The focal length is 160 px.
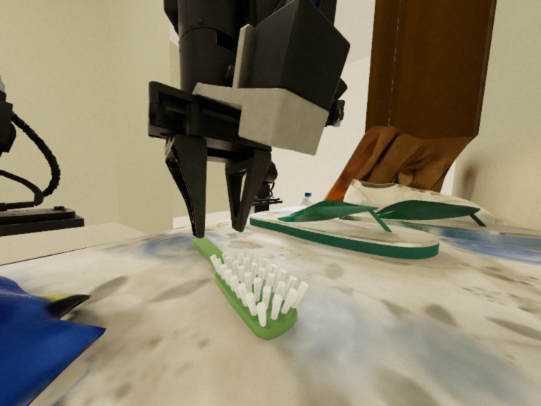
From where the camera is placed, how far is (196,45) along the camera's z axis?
120mm

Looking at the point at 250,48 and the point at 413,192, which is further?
the point at 413,192

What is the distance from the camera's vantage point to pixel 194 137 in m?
0.110

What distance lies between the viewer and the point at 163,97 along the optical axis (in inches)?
4.00

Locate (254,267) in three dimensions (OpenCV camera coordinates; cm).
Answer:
(-1.0, 3.9, 10.0)

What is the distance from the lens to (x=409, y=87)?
0.528 metres

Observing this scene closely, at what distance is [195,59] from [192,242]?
0.524 feet

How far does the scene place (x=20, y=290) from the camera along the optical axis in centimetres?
8.8

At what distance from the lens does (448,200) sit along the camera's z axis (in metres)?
0.338

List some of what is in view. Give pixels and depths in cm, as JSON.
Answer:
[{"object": "flip flop", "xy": [423, 214], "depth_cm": 26.4}, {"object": "green brush", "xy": [242, 292], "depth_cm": 7.7}]

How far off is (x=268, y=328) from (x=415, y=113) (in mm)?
734

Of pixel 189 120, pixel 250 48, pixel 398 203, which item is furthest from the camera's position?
pixel 398 203

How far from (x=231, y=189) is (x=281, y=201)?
59.3 cm

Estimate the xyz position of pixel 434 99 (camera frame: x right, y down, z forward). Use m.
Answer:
(0.489, -0.307, 0.488)

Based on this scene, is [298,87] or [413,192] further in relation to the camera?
[413,192]

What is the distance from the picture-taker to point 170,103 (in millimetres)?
104

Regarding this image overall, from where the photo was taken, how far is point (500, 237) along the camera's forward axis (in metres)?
0.223

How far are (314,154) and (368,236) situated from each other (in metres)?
0.145
